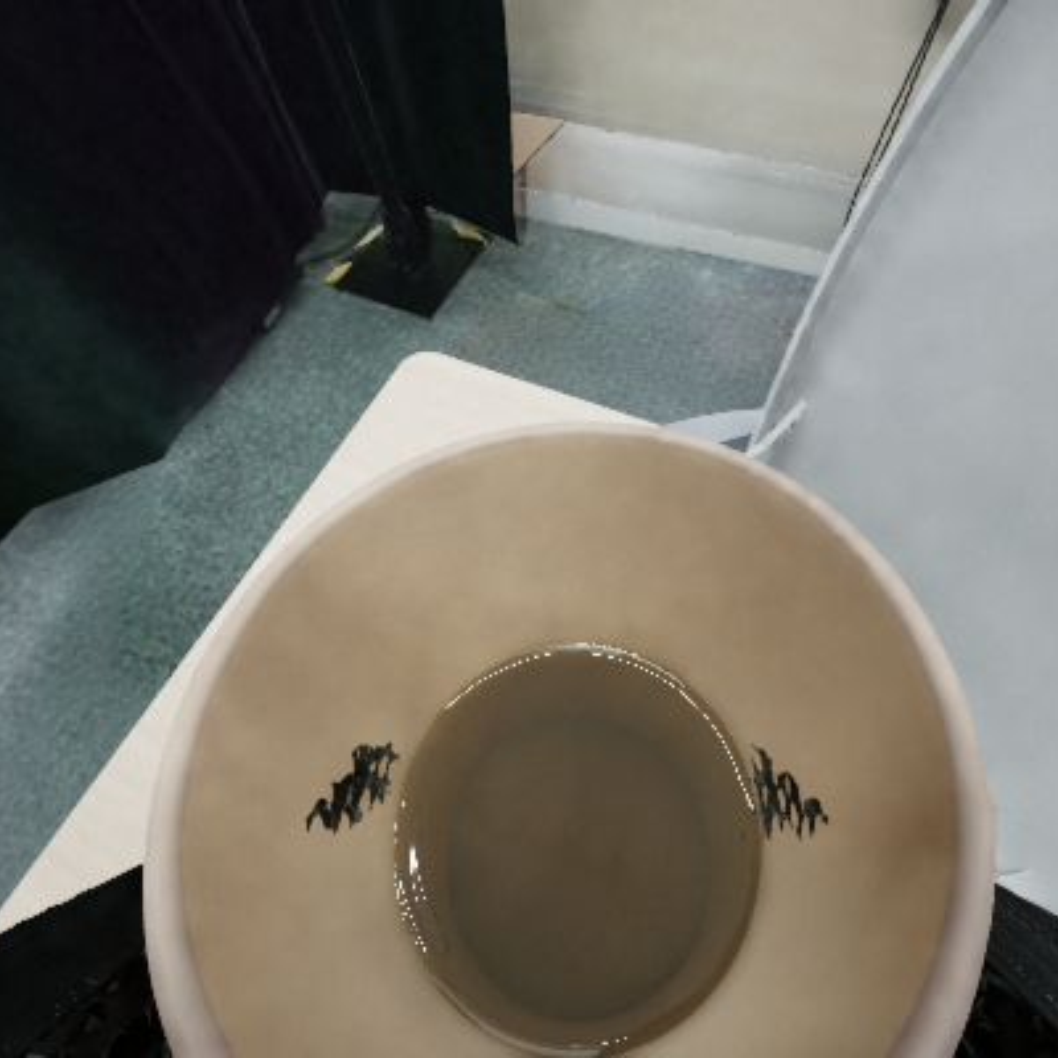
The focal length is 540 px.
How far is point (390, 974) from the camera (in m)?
0.065
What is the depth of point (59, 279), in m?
0.970
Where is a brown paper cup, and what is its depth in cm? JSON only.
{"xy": [535, 887], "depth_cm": 8.3}
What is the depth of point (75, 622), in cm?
108.7
